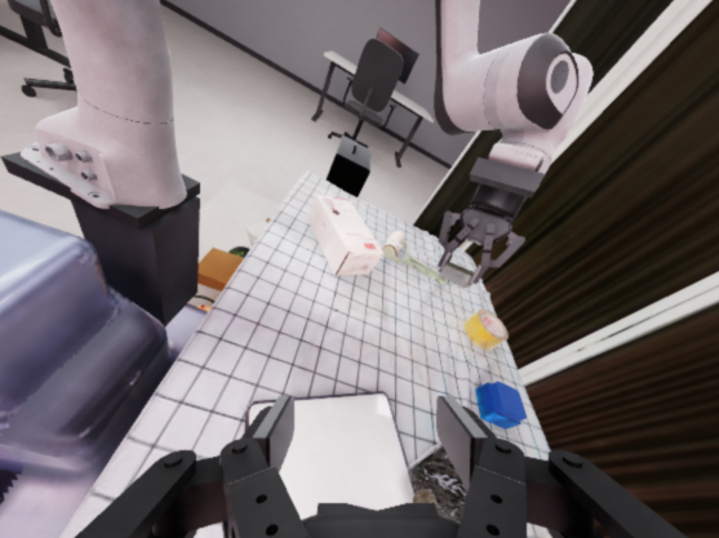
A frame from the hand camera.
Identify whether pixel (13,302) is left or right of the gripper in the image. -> left
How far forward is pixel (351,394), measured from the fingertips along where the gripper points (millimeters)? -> 265
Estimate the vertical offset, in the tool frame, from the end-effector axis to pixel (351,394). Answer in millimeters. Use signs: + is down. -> 114
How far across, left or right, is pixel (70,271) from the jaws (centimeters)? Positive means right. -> -38.7
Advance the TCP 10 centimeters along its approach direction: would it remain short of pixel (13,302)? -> yes
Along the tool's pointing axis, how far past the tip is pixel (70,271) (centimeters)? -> 21.2
